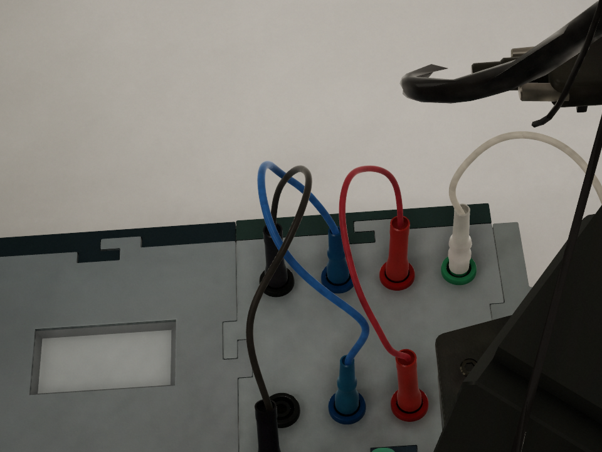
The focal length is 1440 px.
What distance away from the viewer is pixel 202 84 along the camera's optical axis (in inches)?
28.49

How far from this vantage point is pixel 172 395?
52.2 centimetres

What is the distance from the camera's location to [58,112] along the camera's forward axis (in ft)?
2.357

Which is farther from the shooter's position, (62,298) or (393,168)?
(393,168)

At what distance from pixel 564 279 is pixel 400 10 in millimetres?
591

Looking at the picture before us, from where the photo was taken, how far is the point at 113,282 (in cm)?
55.4

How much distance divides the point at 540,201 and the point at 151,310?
0.211 meters

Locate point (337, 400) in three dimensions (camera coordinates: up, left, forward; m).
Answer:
(-0.062, -0.013, 0.507)

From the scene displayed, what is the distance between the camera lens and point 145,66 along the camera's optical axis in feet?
2.406

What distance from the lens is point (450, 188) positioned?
1.664ft

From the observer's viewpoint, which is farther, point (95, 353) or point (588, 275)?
point (95, 353)

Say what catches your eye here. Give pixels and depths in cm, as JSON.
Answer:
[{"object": "blue plug", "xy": [349, 382], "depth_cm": 49.8}, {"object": "red plug", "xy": [412, 400], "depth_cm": 50.3}]

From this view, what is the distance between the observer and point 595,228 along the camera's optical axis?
0.232 meters

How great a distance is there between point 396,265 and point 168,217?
169mm

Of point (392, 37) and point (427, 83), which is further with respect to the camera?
point (392, 37)

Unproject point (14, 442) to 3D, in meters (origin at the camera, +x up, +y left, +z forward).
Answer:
(-0.077, 0.103, 0.515)

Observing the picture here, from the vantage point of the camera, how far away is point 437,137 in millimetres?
693

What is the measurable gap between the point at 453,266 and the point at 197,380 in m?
0.105
